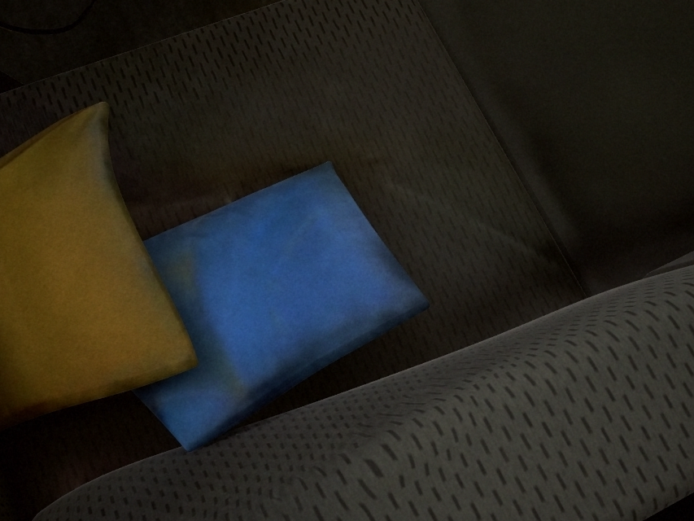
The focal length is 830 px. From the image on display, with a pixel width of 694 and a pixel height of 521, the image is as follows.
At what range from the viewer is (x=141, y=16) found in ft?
4.950

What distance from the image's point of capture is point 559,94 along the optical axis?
1.035 metres

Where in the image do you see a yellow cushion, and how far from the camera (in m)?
(19, 348), 0.743 m

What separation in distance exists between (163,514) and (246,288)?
0.783 ft

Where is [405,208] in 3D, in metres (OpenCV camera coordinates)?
(0.067, -0.059, 0.950)

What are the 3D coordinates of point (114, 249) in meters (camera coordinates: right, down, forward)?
(-0.209, -0.010, 0.741)

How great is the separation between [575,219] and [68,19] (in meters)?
1.001

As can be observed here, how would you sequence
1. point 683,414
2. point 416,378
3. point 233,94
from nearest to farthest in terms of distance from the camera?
point 683,414 → point 416,378 → point 233,94

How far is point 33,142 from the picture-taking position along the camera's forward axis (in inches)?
31.20

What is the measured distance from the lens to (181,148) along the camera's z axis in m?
0.938

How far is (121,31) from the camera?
149.4 cm

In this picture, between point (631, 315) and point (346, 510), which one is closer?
point (346, 510)

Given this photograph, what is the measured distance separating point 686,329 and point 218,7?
1.161 meters

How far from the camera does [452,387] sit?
630 millimetres

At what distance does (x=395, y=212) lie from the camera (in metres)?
0.947

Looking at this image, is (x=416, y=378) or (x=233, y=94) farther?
(x=233, y=94)

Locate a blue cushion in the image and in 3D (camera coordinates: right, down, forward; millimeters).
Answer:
(267, 312), at (-74, 48, 764)

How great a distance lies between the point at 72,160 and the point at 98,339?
17.5 centimetres

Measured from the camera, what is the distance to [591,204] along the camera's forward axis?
3.250 feet
